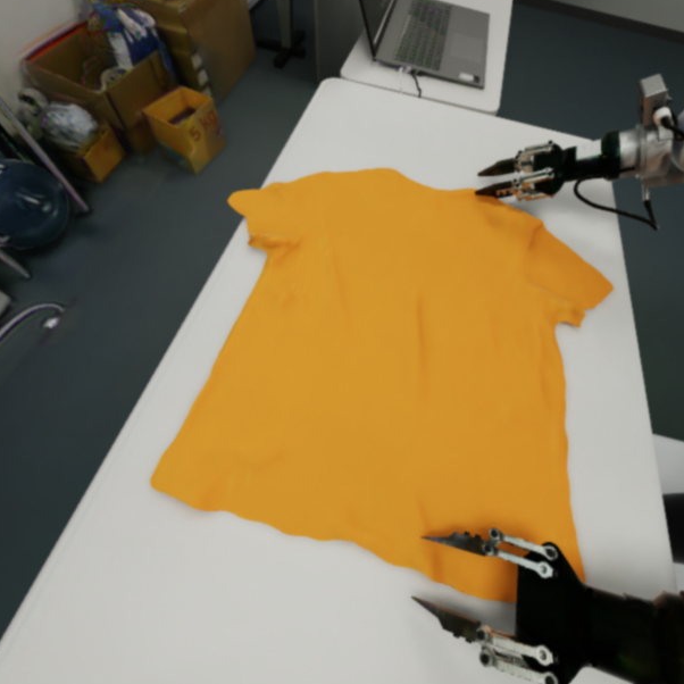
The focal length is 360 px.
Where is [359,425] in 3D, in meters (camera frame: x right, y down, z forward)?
(0.023, 0.093, 0.421)

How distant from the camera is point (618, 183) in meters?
1.705

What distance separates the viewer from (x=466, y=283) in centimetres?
50.4

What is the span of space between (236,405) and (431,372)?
0.764 ft

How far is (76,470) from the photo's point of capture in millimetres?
1125

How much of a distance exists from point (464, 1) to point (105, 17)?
136.2 centimetres

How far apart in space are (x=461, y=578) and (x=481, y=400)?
182 mm

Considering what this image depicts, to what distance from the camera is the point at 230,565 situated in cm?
37.1

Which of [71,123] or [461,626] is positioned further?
[71,123]

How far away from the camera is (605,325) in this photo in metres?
0.484

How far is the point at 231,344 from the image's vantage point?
0.457m

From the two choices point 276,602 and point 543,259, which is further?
point 543,259

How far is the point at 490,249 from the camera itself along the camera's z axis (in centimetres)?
53.1

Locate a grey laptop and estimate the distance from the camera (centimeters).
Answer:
(415, 24), 79.7 centimeters

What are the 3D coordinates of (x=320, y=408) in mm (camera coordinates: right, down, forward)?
(-21, 74, 428)

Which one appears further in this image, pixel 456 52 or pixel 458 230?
pixel 456 52

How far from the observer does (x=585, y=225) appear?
564mm

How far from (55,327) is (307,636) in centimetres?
135.9
